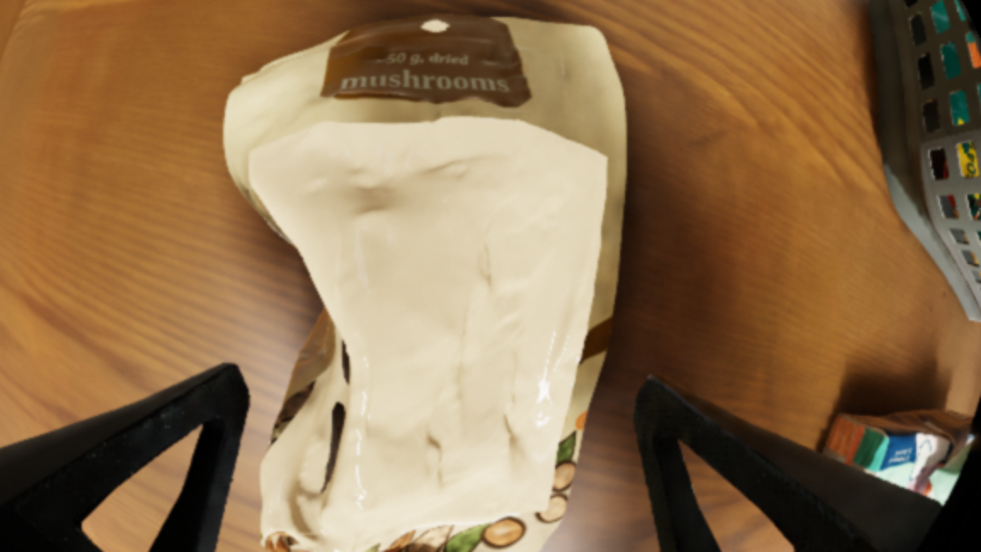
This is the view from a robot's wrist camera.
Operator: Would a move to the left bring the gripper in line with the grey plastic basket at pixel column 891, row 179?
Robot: no
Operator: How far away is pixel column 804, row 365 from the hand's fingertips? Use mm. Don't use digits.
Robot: one hundred ninety-eight millimetres
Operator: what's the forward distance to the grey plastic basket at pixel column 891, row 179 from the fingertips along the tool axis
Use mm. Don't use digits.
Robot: eighty-one millimetres
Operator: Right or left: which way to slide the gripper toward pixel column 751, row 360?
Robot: right
